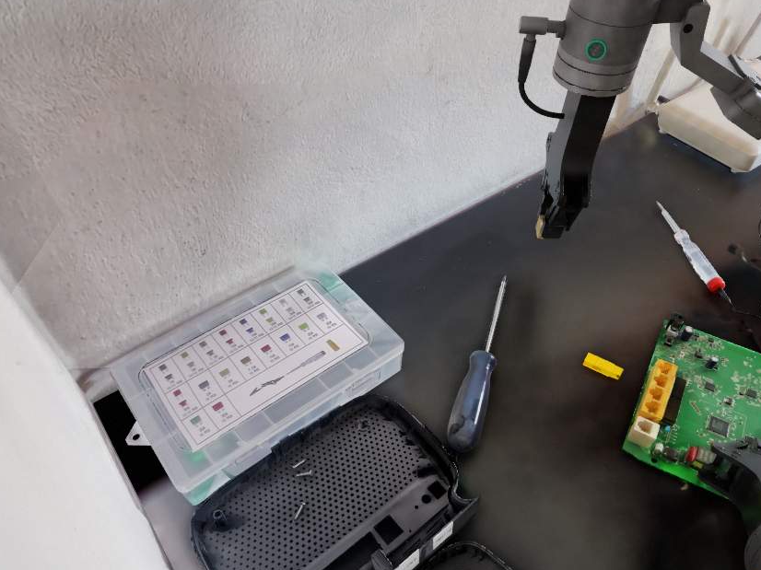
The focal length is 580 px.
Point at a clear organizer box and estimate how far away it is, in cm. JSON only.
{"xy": [260, 350], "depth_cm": 45.4}
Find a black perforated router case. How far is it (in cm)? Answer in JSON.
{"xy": [250, 515], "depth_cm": 40.2}
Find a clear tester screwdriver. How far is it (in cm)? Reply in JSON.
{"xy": [706, 272], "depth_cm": 54.7}
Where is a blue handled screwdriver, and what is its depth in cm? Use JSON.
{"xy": [471, 426], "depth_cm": 42.5}
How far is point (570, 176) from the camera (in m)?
0.46
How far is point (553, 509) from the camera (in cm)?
41.0
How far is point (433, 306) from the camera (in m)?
0.53
